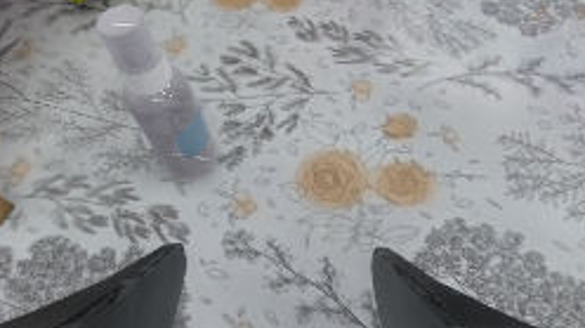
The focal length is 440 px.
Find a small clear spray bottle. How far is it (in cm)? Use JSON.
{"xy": [175, 107], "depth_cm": 20.5}
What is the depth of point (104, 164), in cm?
26.9
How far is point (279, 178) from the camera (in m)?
0.25
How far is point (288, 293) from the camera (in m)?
0.22
